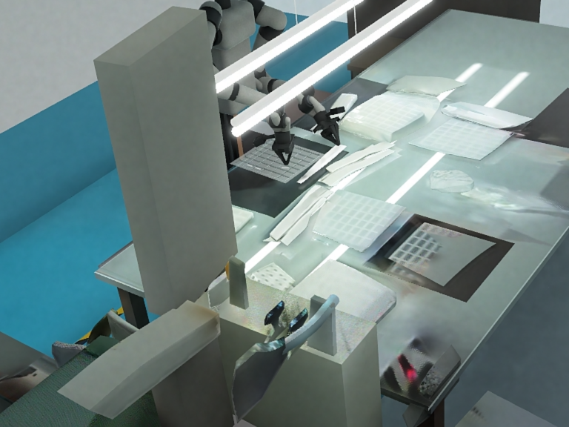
* **viewer distance to the pale square grid sheet at (460, 140):** 3.24 metres.
* **depth reading for the point at (184, 108):** 1.88 metres.
* **depth to the pale folded packet at (479, 118):** 3.36 metres.
